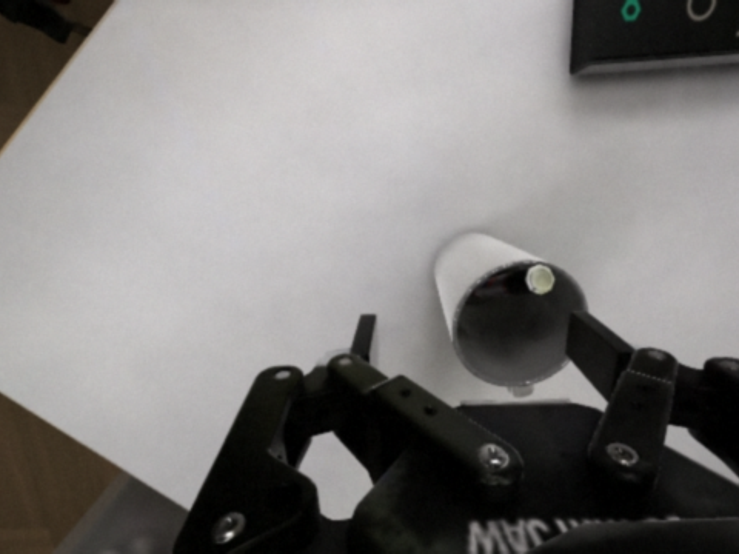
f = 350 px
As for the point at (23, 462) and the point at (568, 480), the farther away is the point at (23, 462).
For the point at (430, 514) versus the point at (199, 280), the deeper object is the point at (199, 280).
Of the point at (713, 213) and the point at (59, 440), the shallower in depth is the point at (713, 213).
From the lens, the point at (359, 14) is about 27.2 centimetres away.
